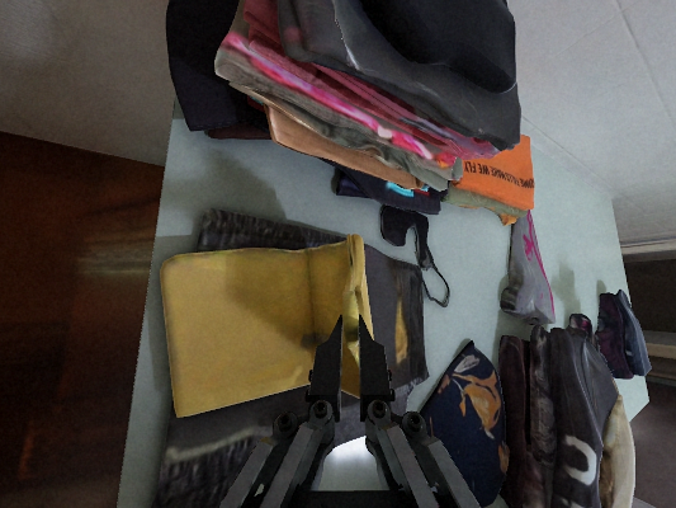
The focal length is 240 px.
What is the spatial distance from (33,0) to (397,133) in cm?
61.4

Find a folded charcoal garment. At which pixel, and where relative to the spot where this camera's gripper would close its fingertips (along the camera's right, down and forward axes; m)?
[585, 419], offset (0.382, 0.220, 0.193)

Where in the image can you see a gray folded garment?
(524,250)

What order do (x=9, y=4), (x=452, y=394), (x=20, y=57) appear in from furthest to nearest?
(x=20, y=57), (x=9, y=4), (x=452, y=394)

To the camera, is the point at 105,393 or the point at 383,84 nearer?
the point at 383,84

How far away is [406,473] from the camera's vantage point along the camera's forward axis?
0.068m

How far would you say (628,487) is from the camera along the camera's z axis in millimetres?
373

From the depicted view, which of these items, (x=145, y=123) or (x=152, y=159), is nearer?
(x=145, y=123)

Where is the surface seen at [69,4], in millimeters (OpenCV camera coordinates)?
(-419, -393, 400)

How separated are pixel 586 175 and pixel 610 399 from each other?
2.711ft

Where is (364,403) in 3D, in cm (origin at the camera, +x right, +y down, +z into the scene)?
(1.2, 6.3, 10.0)

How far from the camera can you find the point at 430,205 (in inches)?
15.04

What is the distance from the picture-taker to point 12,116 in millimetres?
655

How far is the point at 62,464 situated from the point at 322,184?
1.034 metres

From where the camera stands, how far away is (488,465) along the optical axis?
0.369 metres

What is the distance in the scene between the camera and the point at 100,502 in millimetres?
706

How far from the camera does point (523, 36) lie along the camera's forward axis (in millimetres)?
398

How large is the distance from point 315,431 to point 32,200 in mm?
1095

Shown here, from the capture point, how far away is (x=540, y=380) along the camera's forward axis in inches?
15.73
